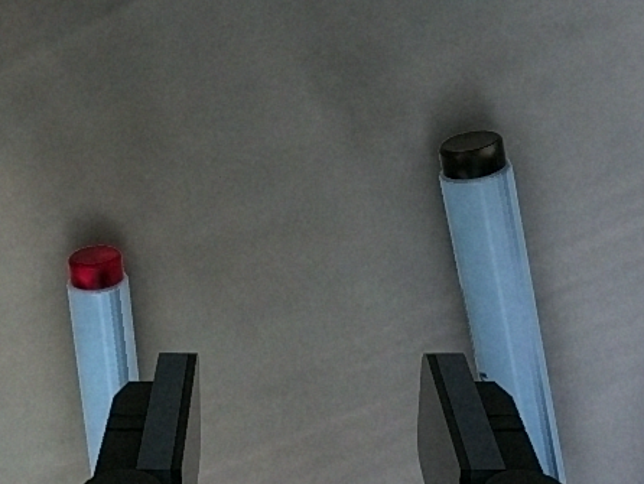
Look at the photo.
In camera coordinates, the spot at (91, 250) has a depth of 252 mm.
Weighing the spot at (472, 152) against the spot at (192, 457) for camera distance, the nearer is the spot at (192, 457).
By my estimate, the black capped white marker at (495, 202) is 234 mm from the camera.
The spot at (90, 260) lies at roughly 247 mm from the camera.
For the spot at (498, 334) versus the spot at (495, 405), closer to the camera is the spot at (495, 405).
From the lens, the spot at (529, 379) is about 250 mm away.
